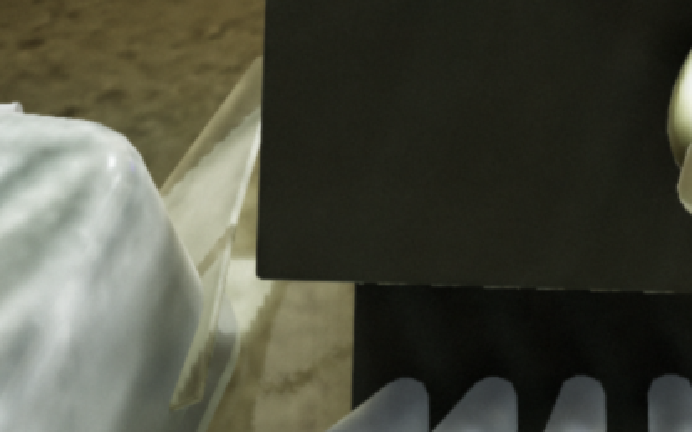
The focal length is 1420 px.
the spot at (x=196, y=119) further from lens than the spot at (x=476, y=74)
True or false? Answer: True.
the spot at (x=642, y=406) further from lens than the spot at (x=609, y=205)
True or false? Answer: True.
the spot at (x=74, y=46) further from lens than the spot at (x=143, y=236)
True or false? Answer: True.
